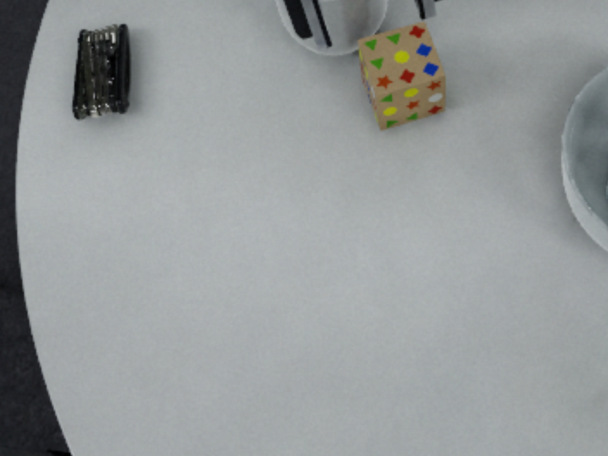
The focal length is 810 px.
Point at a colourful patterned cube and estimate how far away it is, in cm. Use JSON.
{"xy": [408, 82], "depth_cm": 60.0}
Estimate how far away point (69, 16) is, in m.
0.743
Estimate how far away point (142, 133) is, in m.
0.680
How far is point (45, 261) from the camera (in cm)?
64.5
